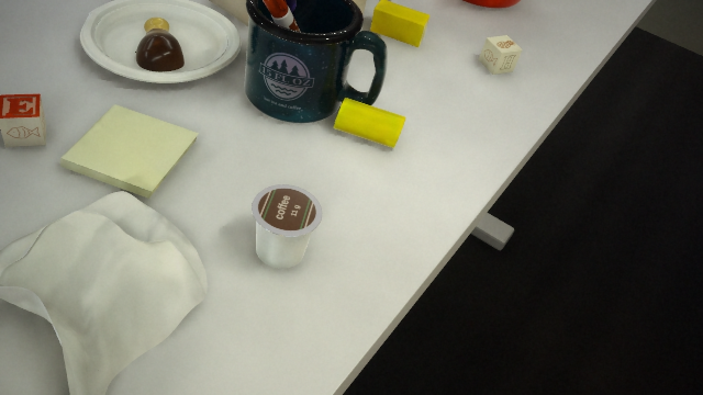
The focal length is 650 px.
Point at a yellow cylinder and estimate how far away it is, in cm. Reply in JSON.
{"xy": [371, 126], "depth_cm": 58.4}
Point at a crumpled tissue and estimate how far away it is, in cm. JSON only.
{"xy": [88, 290], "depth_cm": 42.3}
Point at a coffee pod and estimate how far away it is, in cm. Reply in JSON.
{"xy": [271, 213], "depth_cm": 45.2}
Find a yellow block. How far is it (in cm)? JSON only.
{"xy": [412, 32], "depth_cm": 72.6}
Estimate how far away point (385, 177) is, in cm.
57.1
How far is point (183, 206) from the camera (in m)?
0.504
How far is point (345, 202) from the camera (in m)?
0.540
